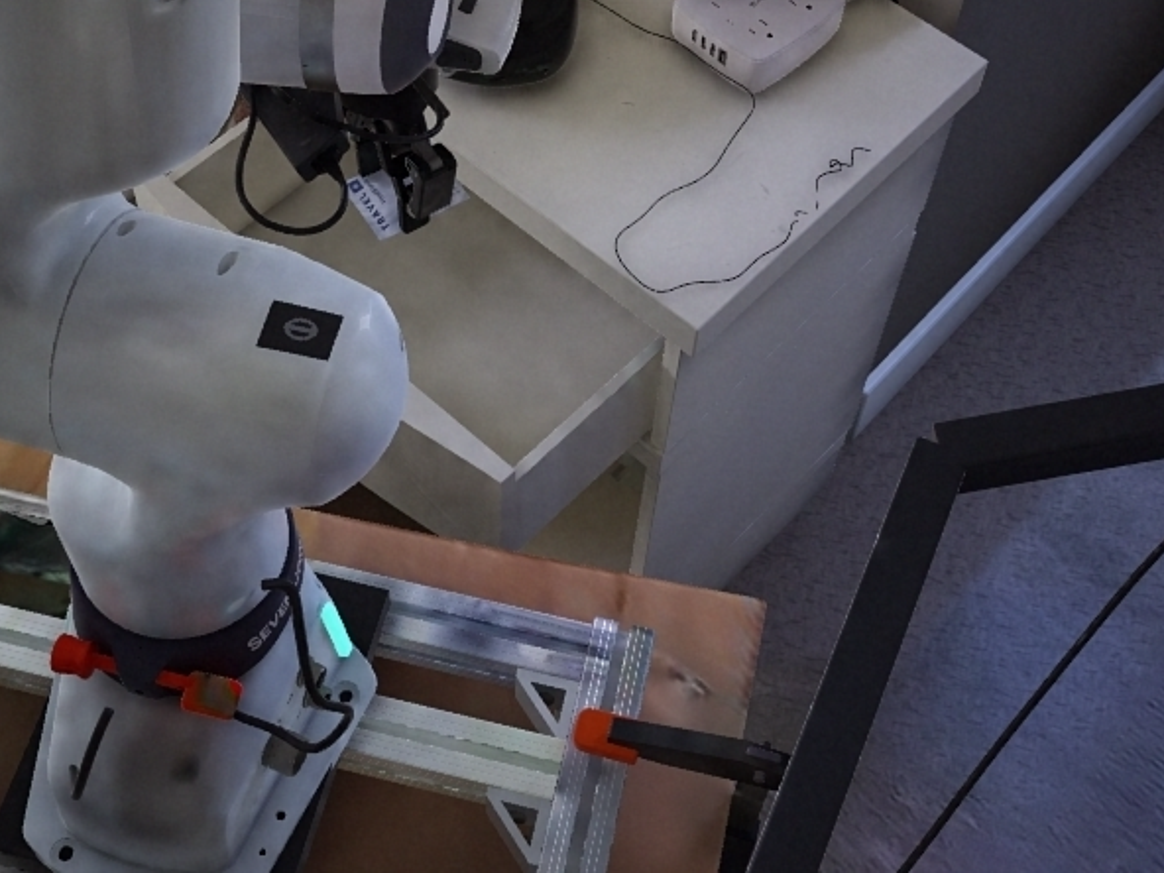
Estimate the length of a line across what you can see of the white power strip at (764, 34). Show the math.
True size ≈ 12.4 cm
Edges: (680, 41), (837, 29)
Apparent size = sqrt((837 - 680)^2 + (41 - 29)^2) = 157 px
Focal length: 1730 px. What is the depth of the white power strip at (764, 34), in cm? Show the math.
Distance = focal length * true size / apparent size = 1730 * 12.4 / 157 = 136.6 cm
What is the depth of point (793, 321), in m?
1.437
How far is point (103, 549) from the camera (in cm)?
79.7
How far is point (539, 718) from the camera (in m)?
1.025
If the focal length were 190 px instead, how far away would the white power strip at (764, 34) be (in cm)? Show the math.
Distance = focal length * true size / apparent size = 190 * 12.4 / 157 = 15.0 cm
